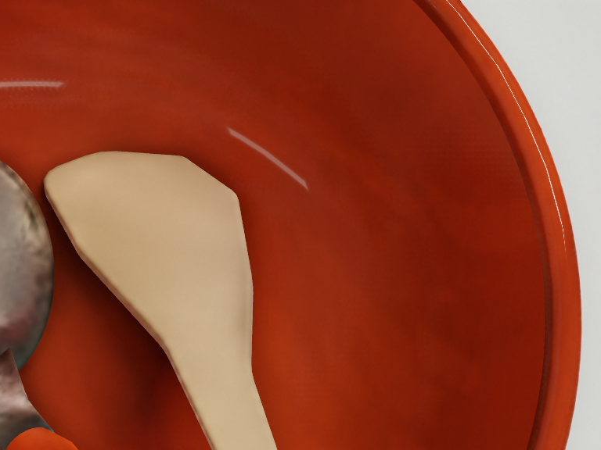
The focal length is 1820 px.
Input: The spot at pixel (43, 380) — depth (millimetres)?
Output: 329 millimetres
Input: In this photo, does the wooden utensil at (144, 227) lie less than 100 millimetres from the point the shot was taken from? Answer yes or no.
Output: no
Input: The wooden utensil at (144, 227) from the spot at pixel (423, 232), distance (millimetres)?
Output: 50 millimetres
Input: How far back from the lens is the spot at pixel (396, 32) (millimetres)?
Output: 311 millimetres
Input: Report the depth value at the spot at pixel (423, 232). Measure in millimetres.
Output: 322 millimetres
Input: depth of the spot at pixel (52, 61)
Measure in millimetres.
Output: 336 millimetres
